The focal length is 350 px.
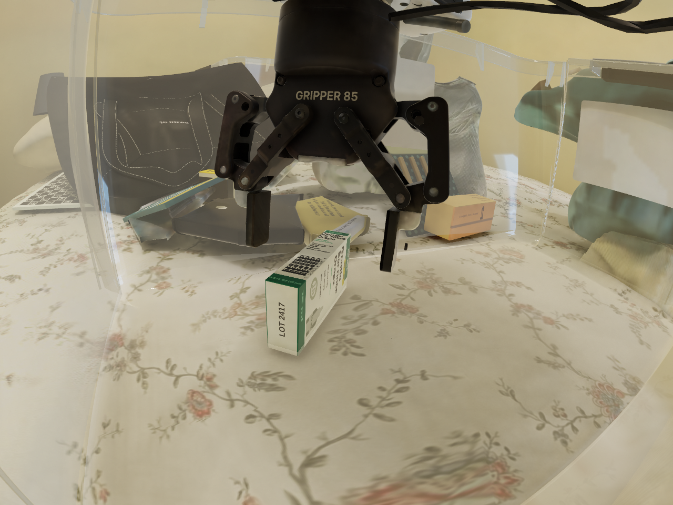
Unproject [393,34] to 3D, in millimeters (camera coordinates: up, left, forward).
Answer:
(124, -32, 171)

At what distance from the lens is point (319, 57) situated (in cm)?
16.2

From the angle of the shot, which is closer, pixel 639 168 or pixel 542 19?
pixel 639 168

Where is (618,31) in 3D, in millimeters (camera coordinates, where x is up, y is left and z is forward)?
(789, -1004, 782)

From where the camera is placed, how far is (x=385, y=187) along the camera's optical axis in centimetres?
19.1

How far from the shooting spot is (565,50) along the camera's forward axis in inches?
39.45

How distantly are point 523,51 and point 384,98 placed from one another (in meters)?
1.473

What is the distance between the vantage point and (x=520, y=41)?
1.173 m

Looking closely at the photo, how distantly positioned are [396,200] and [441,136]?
4.4cm

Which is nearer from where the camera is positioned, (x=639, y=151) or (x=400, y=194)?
(x=400, y=194)

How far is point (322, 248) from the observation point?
24.9 cm

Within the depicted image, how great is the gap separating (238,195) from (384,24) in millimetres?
142

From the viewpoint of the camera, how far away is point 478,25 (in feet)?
4.398

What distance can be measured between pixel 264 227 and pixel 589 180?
0.359 m

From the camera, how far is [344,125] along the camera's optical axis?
18.5 cm

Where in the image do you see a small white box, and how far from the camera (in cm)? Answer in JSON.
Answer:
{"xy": [292, 321], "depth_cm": 20.2}

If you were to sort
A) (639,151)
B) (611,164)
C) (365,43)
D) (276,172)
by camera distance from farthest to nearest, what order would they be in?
(611,164) → (639,151) → (276,172) → (365,43)

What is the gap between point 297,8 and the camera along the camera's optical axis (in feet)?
0.521
